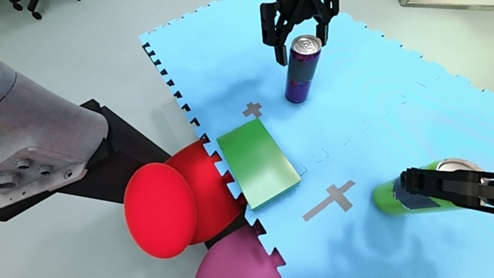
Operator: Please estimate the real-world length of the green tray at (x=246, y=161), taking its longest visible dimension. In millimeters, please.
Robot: 163 mm
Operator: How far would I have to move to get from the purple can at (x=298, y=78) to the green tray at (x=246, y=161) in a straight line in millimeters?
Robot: 199 mm
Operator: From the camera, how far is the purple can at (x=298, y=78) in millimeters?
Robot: 369 mm
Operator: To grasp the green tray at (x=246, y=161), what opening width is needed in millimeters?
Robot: 103 mm
